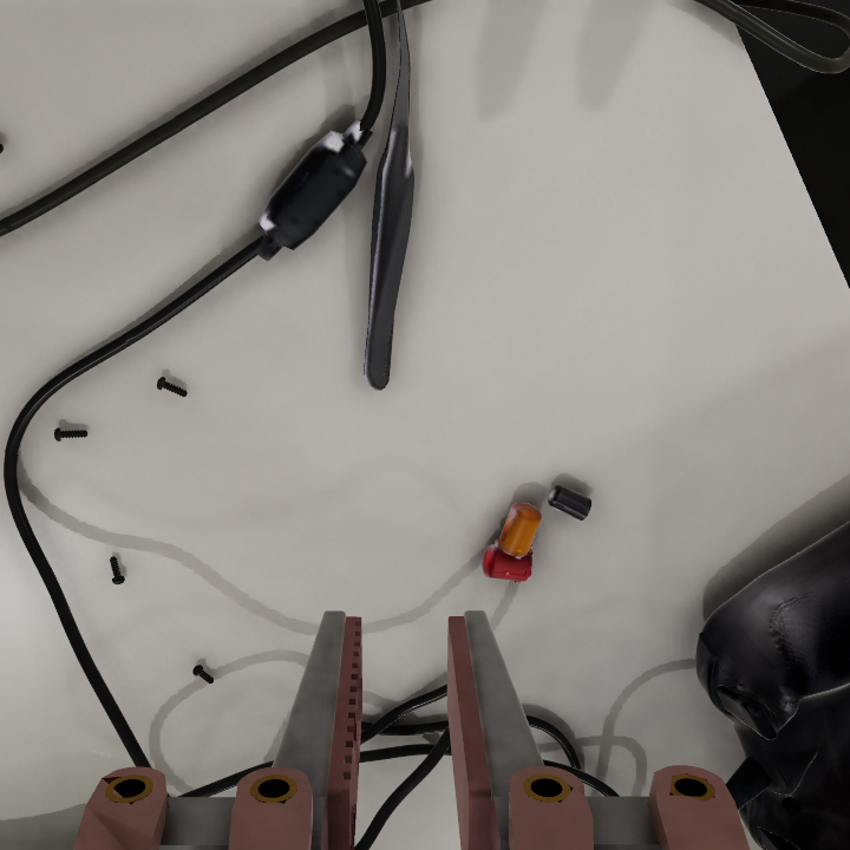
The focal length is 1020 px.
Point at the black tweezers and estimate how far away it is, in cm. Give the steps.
Position in the image: (393, 195)
Opposite edges: (374, 389), (408, 49)
Size in pixels = sqrt((408 - 374)^2 + (389 - 49)^2) = 342 px
Physical size ≈ 9.5 cm
Depth = focal length * physical size / size in pixels = 1020 * 9.5 / 342 = 28.3 cm
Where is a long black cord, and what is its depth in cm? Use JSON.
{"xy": [265, 72], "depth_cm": 25.6}
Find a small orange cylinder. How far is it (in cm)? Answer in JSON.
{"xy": [512, 535], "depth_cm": 32.0}
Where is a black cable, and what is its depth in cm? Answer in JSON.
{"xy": [337, 150], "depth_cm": 26.2}
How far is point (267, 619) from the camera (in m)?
0.337
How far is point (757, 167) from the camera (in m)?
0.286
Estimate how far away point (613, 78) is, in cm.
27.1
